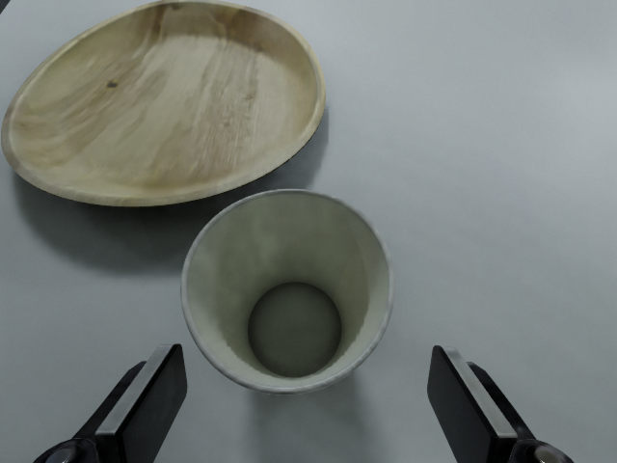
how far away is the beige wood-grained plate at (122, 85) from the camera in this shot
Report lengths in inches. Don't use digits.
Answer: twelve inches
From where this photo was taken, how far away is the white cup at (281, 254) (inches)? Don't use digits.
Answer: seven inches
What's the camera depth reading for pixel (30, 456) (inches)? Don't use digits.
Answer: six inches
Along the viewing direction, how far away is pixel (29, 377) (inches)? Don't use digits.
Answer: seven inches
